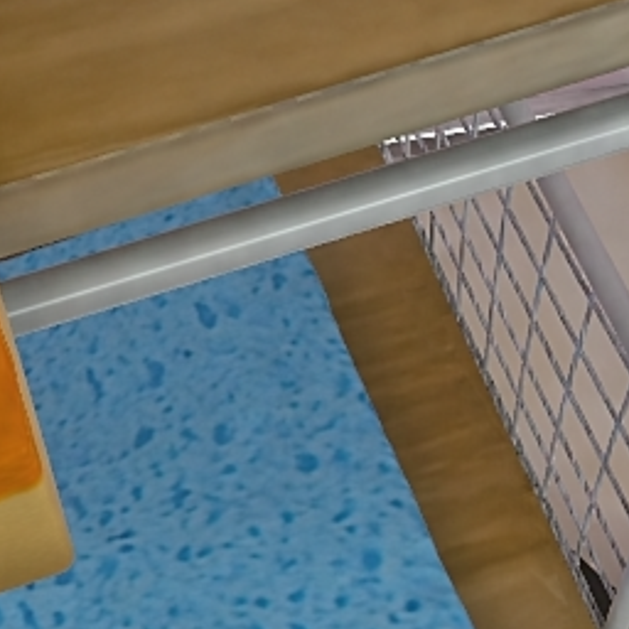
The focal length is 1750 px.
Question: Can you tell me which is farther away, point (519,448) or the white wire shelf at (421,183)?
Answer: Point (519,448)

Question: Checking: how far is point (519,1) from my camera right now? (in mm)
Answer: 131 mm

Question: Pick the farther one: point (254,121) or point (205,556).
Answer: Point (205,556)

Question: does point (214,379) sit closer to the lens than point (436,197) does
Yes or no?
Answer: No

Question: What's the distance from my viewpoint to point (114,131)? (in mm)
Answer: 126 mm

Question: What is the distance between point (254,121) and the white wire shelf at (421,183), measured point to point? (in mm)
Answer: 16 mm

